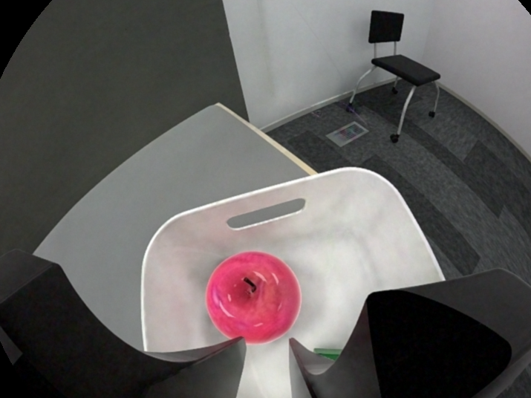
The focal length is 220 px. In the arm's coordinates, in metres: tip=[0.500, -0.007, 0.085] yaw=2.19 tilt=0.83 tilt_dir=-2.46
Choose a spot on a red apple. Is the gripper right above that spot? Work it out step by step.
Red apple: at (255, 289)
Where the gripper would land: (276, 338)
Error right in the picture ≈ -0.014 m
Error up in the picture ≈ 0.038 m
Picture right, in the arm's axes = (cos(yaw), sin(yaw)) = (cos(2.19), sin(2.19)) = (-0.580, 0.814)
Picture up, in the arm's axes = (-sin(yaw), cos(yaw)) = (-0.814, -0.580)
Move = error right × picture right + error up × picture up = -0.014 × (-0.580, 0.814) + 0.038 × (-0.814, -0.580) = (-0.023, -0.033) m
Goal = tip + move = (0.500, -0.007) + (-0.023, -0.033) = (0.477, -0.040) m
Length of the move = √((-0.023)² + (-0.033)²) = 0.040 m
Lined up (within 0.02 m)? 0.040 ≥ 0.02, so no
